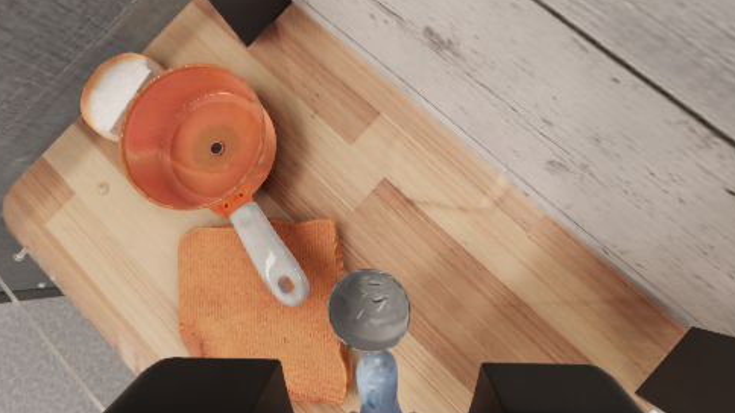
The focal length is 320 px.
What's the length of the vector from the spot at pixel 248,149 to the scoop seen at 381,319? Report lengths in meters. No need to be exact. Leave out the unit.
0.14
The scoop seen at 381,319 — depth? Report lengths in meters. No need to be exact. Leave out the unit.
0.15
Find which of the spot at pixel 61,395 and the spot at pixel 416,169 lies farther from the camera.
spot at pixel 61,395
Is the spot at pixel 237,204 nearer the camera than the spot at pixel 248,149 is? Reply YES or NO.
YES.
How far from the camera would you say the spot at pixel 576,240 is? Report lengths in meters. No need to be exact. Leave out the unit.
0.18
